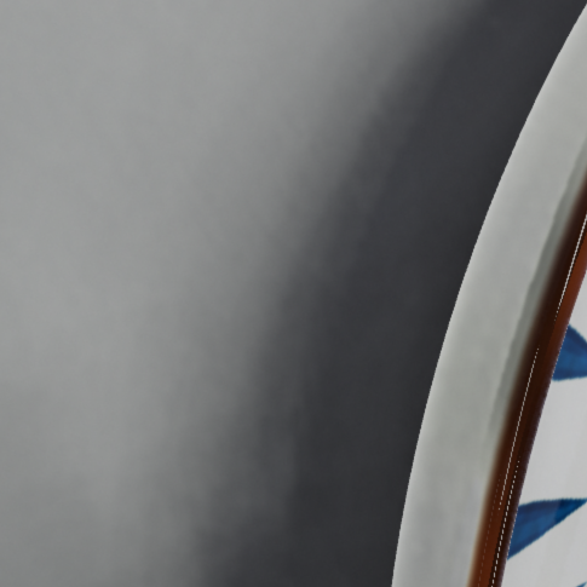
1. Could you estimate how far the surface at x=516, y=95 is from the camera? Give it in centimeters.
It's about 16.0 cm away.
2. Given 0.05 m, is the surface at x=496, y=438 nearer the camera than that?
no
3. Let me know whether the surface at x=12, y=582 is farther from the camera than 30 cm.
no
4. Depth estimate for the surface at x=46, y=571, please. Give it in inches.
The depth is 5.1 in.
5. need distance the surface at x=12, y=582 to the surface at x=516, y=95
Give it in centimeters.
About 9.6 cm, straight-line.
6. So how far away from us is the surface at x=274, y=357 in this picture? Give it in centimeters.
The surface at x=274, y=357 sits about 14.4 cm away.
